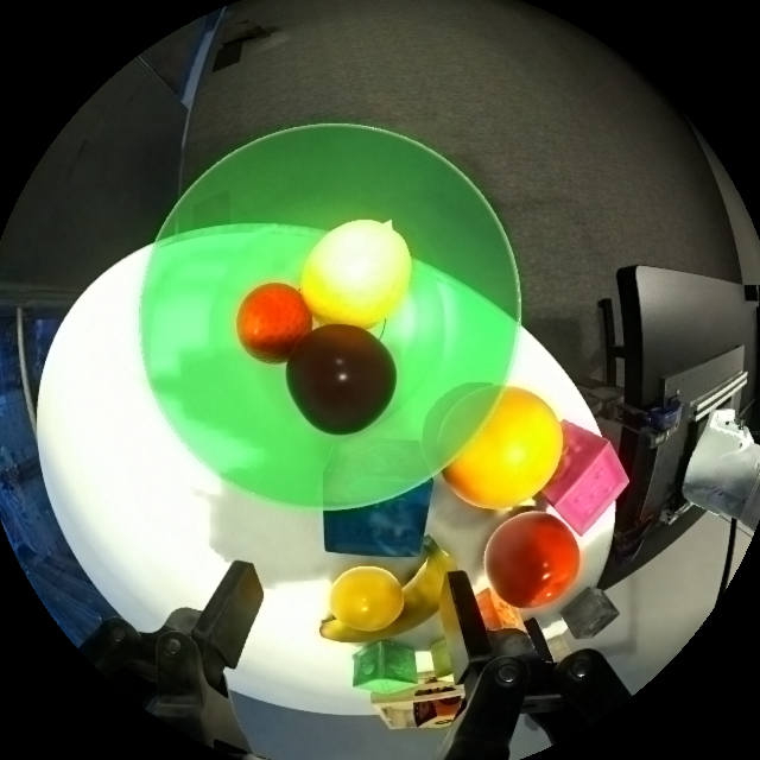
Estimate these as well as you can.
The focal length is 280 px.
Do I correct left or right to get aligned with the red fruit @ (x=530, y=551)?
(A) right (B) left
A
sideways move needed to align with the gray cube @ (x=578, y=613)?
(A) left: 26.4 cm (B) right: 26.4 cm
B
I need to line up with the green cube @ (x=379, y=660). How far sideways?
right: 1.1 cm
Hey, is the hand aimed at the yellow fruit @ (x=361, y=593) to within about 4.8 cm?
(A) No (B) Yes
A
Camera view: the point at (x=196, y=537) left or right of the gripper?
(A) left (B) right
A
Is the point at (x=392, y=289) found on the right side of the jaws from the camera's view?
(A) Yes (B) No
A
The gripper needs to line up with the yellow lemon @ (x=375, y=271); what side-to-side move does that take?
right: 1.0 cm
In the image from the wrist camera, what shift lines the gripper up on the dark plum?
(A) right: 0.3 cm, down: 7.0 cm (B) right: 0.3 cm, up: 7.0 cm
B
